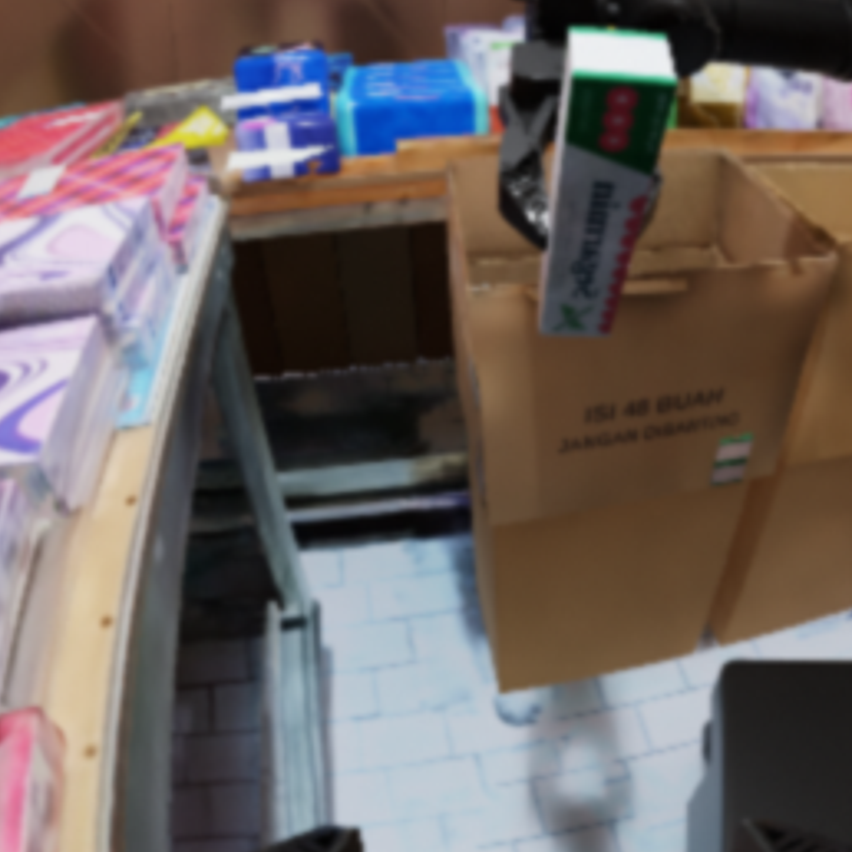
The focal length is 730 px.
Q1. How far does the hand need to go straight ahead to be even with the toothpaste box at pixel [596, 262], in mm?
A1. roughly 288 millimeters

Q2. how much do we translate the arm in the plane normal to the approach direction to target the toothpaste box at pixel [596, 262]
[mm]
A2. right 32 millimeters, up 102 millimeters

Q3. The spot at pixel [579, 150]: how far in front of the fingers, along the direction the hand points, in mm?
A3. roughly 221 millimeters

Q4. can u tell if the spot at pixel [8, 546] is left or right of gripper
A4. left

Q5. Does reaching the spot at pixel [579, 150] mean moving the hand left or right?
A5. right

Q6. Find the distance between the spot at pixel [8, 546] and the camera. [mm]
A6. roughly 319 millimeters

